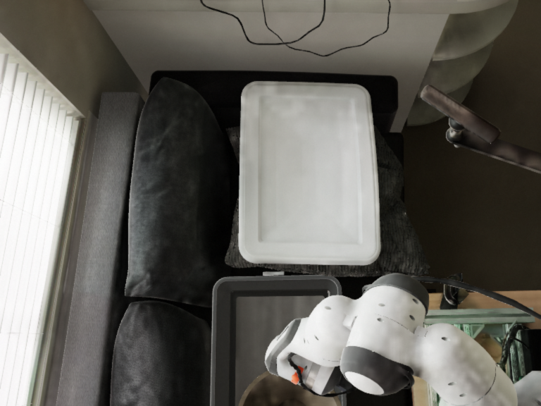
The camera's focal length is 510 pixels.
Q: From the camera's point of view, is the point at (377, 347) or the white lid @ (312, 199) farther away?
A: the white lid @ (312, 199)
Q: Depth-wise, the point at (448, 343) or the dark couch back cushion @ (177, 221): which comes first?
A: the point at (448, 343)
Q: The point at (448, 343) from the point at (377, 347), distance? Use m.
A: 0.11 m
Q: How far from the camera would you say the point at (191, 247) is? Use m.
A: 1.50 m
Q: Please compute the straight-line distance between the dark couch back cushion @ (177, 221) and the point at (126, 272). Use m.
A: 0.24 m
